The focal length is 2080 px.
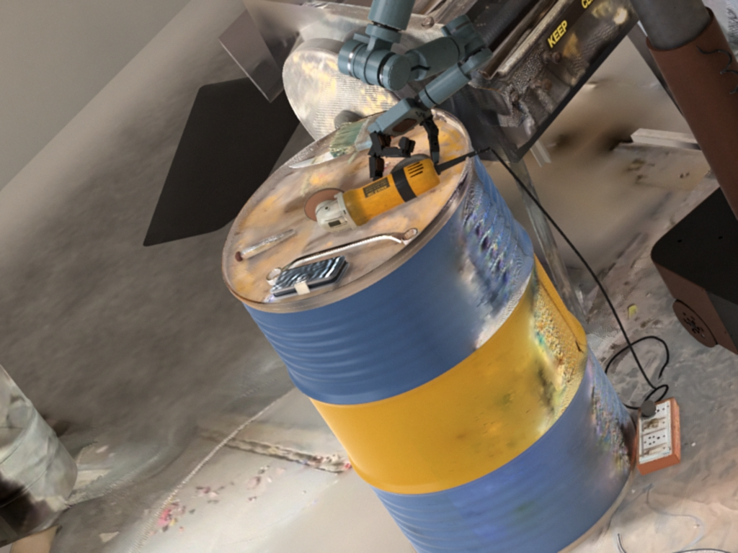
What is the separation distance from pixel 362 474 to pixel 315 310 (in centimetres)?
58.8

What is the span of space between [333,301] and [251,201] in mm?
524

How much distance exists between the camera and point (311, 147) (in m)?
4.743

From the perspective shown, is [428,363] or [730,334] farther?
[730,334]

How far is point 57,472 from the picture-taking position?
5865 millimetres

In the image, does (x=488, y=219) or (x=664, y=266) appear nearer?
(x=488, y=219)

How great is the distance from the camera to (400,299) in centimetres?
427.8

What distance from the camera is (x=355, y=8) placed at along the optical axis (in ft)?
16.133

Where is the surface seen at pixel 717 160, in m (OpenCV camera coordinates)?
(0.770, -0.257, 4.592)

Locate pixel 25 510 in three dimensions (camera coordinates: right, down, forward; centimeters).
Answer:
(-96.2, 65.5, 582.2)

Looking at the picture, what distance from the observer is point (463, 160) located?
4.359 meters

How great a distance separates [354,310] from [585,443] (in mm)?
701

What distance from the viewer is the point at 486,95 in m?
4.767

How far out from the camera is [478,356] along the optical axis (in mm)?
4406

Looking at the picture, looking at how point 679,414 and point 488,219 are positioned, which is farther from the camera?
point 679,414

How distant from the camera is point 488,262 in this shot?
4383 mm

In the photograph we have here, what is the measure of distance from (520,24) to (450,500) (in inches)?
43.69
